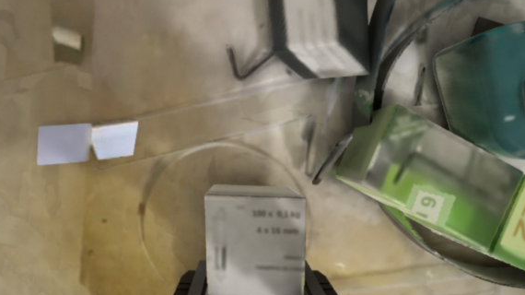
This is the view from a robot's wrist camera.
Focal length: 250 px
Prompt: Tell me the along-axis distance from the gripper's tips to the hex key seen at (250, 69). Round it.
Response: 3 cm

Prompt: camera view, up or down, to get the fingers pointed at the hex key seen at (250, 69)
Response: up

